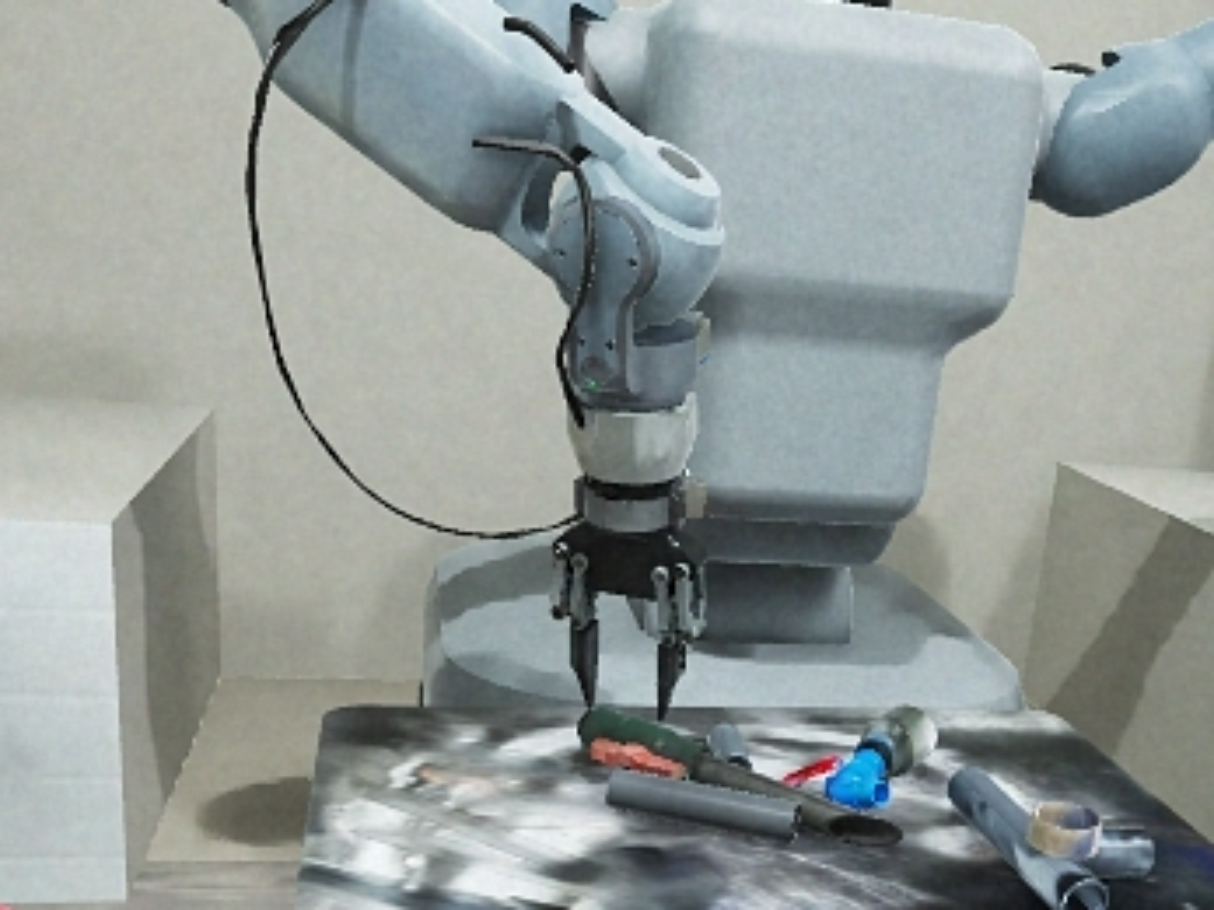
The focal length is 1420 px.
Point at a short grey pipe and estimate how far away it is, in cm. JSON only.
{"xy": [743, 803], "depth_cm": 91.2}
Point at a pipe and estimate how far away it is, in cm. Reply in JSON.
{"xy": [652, 747], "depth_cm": 97.4}
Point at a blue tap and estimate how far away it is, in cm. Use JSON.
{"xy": [900, 754], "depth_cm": 101.8}
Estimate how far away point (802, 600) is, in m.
1.317
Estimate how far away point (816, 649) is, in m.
1.316
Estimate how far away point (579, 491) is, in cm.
85.9
